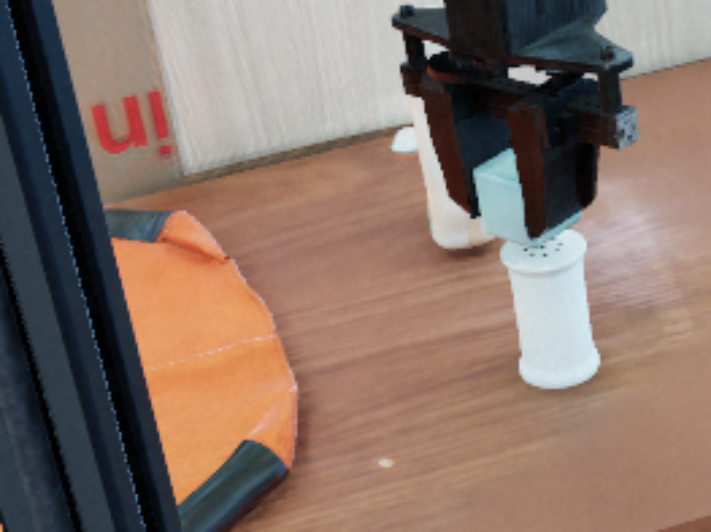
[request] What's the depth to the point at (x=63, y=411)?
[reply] 228 mm
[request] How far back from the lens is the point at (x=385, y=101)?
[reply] 758 mm
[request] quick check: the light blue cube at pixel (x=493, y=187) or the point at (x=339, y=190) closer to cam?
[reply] The light blue cube at pixel (x=493, y=187)
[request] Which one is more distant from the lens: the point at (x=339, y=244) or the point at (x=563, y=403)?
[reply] The point at (x=339, y=244)
